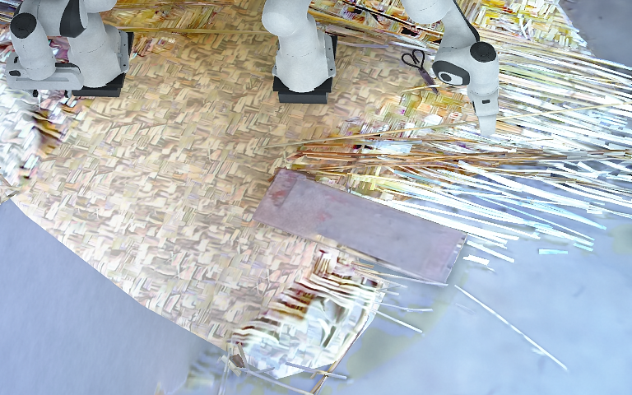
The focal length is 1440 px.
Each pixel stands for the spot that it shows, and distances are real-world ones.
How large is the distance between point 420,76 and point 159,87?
2.543ft

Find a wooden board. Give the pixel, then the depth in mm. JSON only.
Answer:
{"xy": [425, 241], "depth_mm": 3865}

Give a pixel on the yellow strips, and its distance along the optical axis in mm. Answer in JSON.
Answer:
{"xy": [141, 2], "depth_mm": 4468}

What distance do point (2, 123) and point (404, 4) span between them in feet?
4.242

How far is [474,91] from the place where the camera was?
3.918 metres

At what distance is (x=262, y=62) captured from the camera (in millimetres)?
4301

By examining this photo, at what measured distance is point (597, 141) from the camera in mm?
4005

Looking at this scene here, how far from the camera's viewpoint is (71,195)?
4087 millimetres

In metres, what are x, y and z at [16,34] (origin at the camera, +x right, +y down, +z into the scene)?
(-0.751, -0.408, 3.613)

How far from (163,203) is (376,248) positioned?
0.628 meters

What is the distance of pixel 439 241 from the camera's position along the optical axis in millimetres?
3861

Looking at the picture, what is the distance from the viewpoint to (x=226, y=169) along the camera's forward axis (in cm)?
408.7

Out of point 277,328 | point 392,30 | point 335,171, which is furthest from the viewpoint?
point 392,30

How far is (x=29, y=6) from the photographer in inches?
144.98

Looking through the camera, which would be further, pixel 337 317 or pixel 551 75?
pixel 551 75

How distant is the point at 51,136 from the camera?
420.2 centimetres

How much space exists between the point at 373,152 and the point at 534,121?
0.466 m

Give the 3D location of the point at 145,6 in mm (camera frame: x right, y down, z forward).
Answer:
(-529, -593, 4456)

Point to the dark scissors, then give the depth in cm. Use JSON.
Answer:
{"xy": [421, 72], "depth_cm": 422.4}
